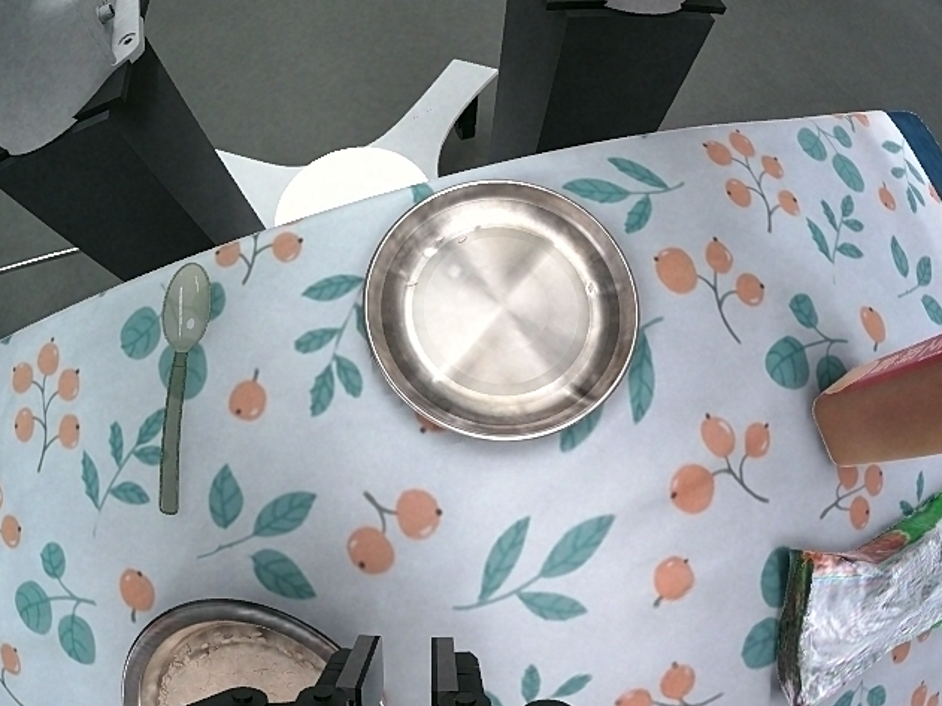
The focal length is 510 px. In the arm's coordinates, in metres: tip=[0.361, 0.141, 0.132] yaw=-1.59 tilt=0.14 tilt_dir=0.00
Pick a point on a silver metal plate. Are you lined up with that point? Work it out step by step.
Silver metal plate: pixel (517, 351)
Spot straight below the gripper: (420, 605)
Offset right in the picture ≈ 0.048 m
Offset up in the picture ≈ 0.125 m
Picture right, in the arm's axes = (cos(yaw), sin(yaw)) = (cos(-1.59), sin(-1.59)) = (-0.019, -1.000)
Picture up, in the arm's axes = (-sin(yaw), cos(yaw)) = (1.000, -0.019)
Move = offset right · picture right + offset up · picture up = 0.048 · (-0.019, -1.000) + 0.125 · (1.000, -0.019) = (0.124, -0.050) m
Goal = tip + move = (0.361, 0.141) + (0.124, -0.050) = (0.485, 0.091) m
Length of the move = √(0.124² + (-0.050)²) = 0.134 m
Lined up (within 0.02 m)? 0.134 ≥ 0.02, so no
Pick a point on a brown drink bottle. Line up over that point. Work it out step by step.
Brown drink bottle: pixel (932, 379)
Spot straight below the gripper: (420, 605)
Offset right in the picture ≈ 0.223 m
Offset up in the picture ≈ 0.087 m
Picture right, in the arm's axes = (cos(yaw), sin(yaw)) = (cos(-1.59), sin(-1.59)) = (-0.019, -1.000)
Picture up, in the arm's axes = (-sin(yaw), cos(yaw)) = (1.000, -0.019)
Move = offset right · picture right + offset up · picture up = 0.223 · (-0.019, -1.000) + 0.087 · (1.000, -0.019) = (0.083, -0.225) m
Goal = tip + move = (0.361, 0.141) + (0.083, -0.225) = (0.444, -0.084) m
Length of the move = √(0.083² + (-0.225)²) = 0.240 m
Lined up before moving (within 0.02 m)? 0.240 ≥ 0.02, so no
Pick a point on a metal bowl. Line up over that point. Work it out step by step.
Metal bowl: pixel (142, 681)
Spot straight below the gripper: (420, 605)
Offset right in the picture ≈ -0.130 m
Offset up in the picture ≈ -0.046 m
Picture right, in the arm's axes = (cos(yaw), sin(yaw)) = (cos(-1.59), sin(-1.59)) = (-0.019, -1.000)
Picture up, in the arm's axes = (-sin(yaw), cos(yaw)) = (1.000, -0.019)
Move = offset right · picture right + offset up · picture up = -0.130 · (-0.019, -1.000) + (-0.046) · (1.000, -0.019) = (-0.044, 0.131) m
Goal = tip + move = (0.361, 0.141) + (-0.044, 0.131) = (0.317, 0.272) m
Length of the move = √((-0.044)² + 0.131²) = 0.138 m
Lined up before moving (within 0.02 m)? 0.138 ≥ 0.02, so no
